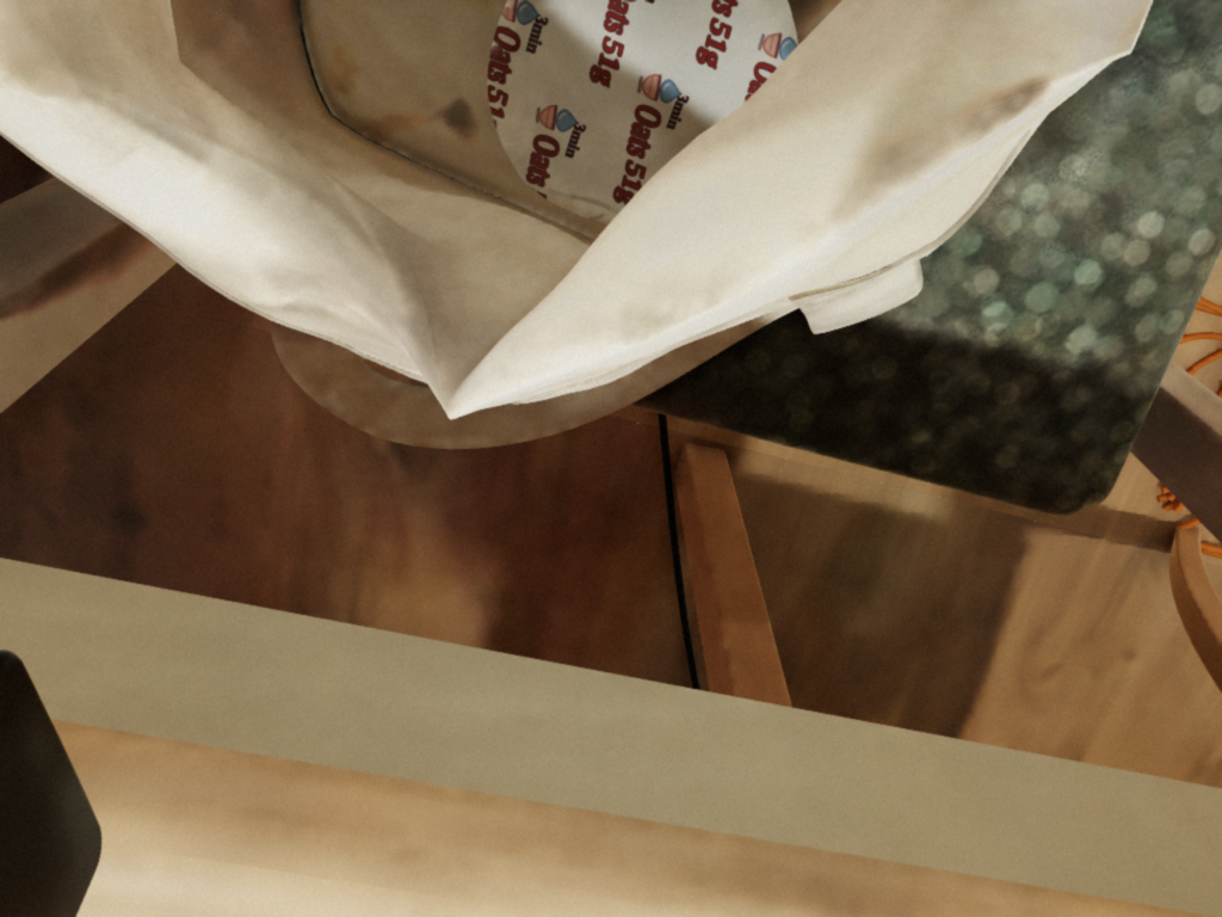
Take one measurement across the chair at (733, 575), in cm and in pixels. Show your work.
Real span: about 5.3 cm
Opposite edges: (692, 587), (756, 570)
Span in the image = sqrt((756 - 692)^2 + (587 - 570)^2) = 66 px
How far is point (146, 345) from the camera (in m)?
0.960
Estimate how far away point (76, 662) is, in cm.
26.8
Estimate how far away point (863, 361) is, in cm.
48.3
